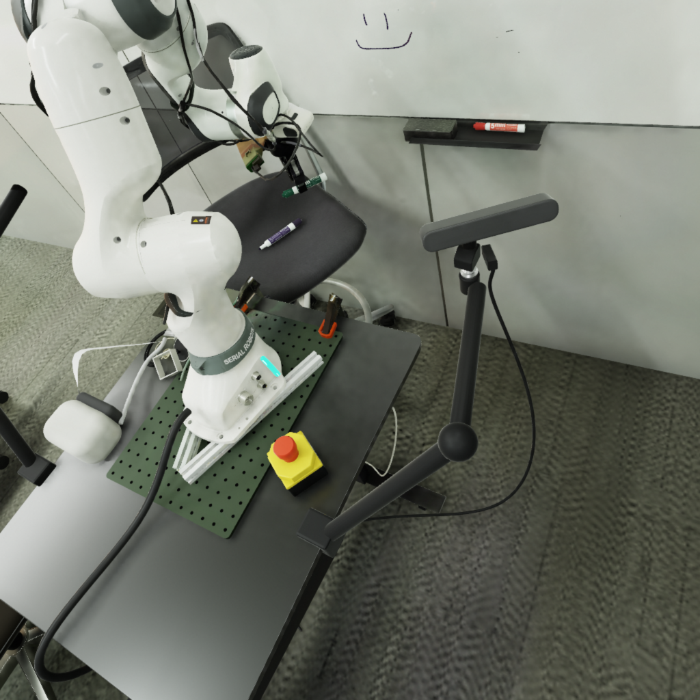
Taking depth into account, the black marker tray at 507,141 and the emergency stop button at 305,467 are 0.89 m apart.
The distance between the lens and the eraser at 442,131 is 1.24 m.
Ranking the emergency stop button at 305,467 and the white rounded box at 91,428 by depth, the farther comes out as the white rounded box.
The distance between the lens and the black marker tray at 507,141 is 1.21 m.
